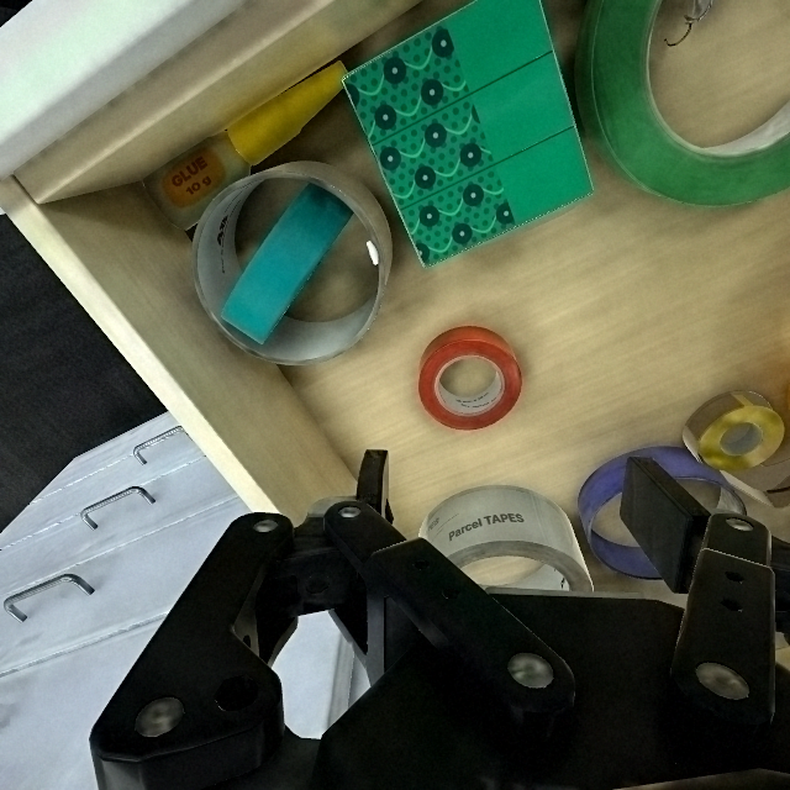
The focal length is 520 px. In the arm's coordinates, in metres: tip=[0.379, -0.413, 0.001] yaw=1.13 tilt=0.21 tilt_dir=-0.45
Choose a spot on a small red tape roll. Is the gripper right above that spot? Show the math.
Small red tape roll: at (435, 398)
Spot straight below the gripper: (475, 348)
Error right in the picture ≈ -0.019 m
Error up in the picture ≈ -0.028 m
Picture right, in the arm's axes = (cos(yaw), sin(yaw)) = (cos(1.13), sin(1.13)) = (0.427, 0.904)
Picture up, in the arm's axes = (-sin(yaw), cos(yaw)) = (-0.904, 0.427)
Move = error right × picture right + error up × picture up = -0.019 × (0.427, 0.904) + (-0.028) × (-0.904, 0.427) = (0.017, -0.029) m
Target = tip + move = (0.379, -0.413) + (0.017, -0.029) = (0.396, -0.442) m
Distance to move = √(0.017² + (-0.029)²) = 0.034 m
Lined up (within 0.02 m)? 0.034 ≥ 0.02, so no
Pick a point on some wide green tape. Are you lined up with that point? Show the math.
Wide green tape: at (614, 53)
Spot straight below the gripper: (475, 348)
Error right in the picture ≈ 0.042 m
Error up in the picture ≈ 0.123 m
Picture right, in the arm's axes = (cos(yaw), sin(yaw)) = (cos(1.13), sin(1.13)) = (0.427, 0.904)
Picture up, in the arm's axes = (-sin(yaw), cos(yaw)) = (-0.904, 0.427)
Move = error right × picture right + error up × picture up = 0.042 × (0.427, 0.904) + 0.123 × (-0.904, 0.427) = (-0.093, 0.090) m
Target = tip + move = (0.379, -0.413) + (-0.093, 0.090) = (0.286, -0.323) m
Distance to move = √((-0.093)² + 0.090²) = 0.129 m
Lined up (within 0.02 m)? 0.129 ≥ 0.02, so no
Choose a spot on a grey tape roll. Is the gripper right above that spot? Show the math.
Grey tape roll: at (211, 258)
Spot straight below the gripper: (475, 348)
Error right in the picture ≈ -0.121 m
Error up in the picture ≈ 0.047 m
Picture right, in the arm's axes = (cos(yaw), sin(yaw)) = (cos(1.13), sin(1.13)) = (0.427, 0.904)
Picture up, in the arm's axes = (-sin(yaw), cos(yaw)) = (-0.904, 0.427)
Move = error right × picture right + error up × picture up = -0.121 × (0.427, 0.904) + 0.047 × (-0.904, 0.427) = (-0.094, -0.089) m
Target = tip + move = (0.379, -0.413) + (-0.094, -0.089) = (0.285, -0.502) m
Distance to move = √((-0.094)² + (-0.089)²) = 0.129 m
Lined up (within 0.02 m)? 0.129 ≥ 0.02, so no
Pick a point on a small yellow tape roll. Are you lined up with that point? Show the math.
Small yellow tape roll: at (740, 415)
Spot straight below the gripper: (475, 348)
Error right in the picture ≈ 0.142 m
Error up in the picture ≈ -0.037 m
Picture right, in the arm's axes = (cos(yaw), sin(yaw)) = (cos(1.13), sin(1.13)) = (0.427, 0.904)
Picture up, in the arm's axes = (-sin(yaw), cos(yaw)) = (-0.904, 0.427)
Move = error right × picture right + error up × picture up = 0.142 × (0.427, 0.904) + (-0.037) × (-0.904, 0.427) = (0.094, 0.113) m
Target = tip + move = (0.379, -0.413) + (0.094, 0.113) = (0.473, -0.300) m
Distance to move = √(0.094² + 0.113²) = 0.147 m
Lined up (within 0.02 m)? 0.147 ≥ 0.02, so no
